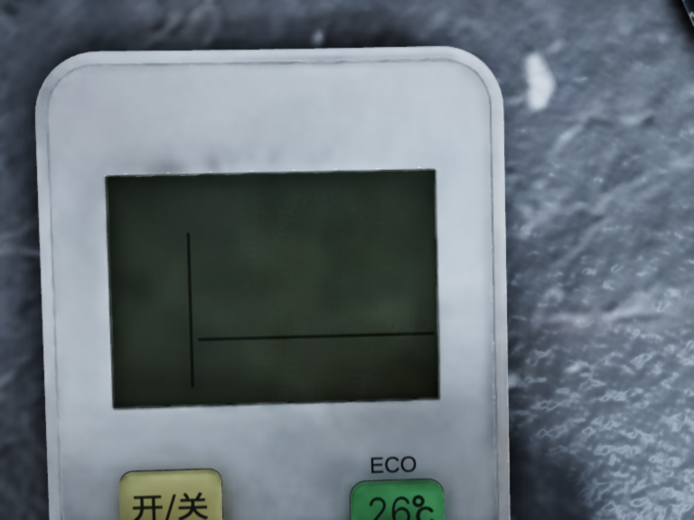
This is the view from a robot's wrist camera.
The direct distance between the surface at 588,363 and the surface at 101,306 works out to 0.065 metres.
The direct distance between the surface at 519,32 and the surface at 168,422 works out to 0.068 metres.
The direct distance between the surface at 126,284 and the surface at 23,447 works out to 0.033 metres.
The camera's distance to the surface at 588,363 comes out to 0.115 metres.
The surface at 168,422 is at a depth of 0.096 metres.
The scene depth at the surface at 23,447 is 0.112 metres.
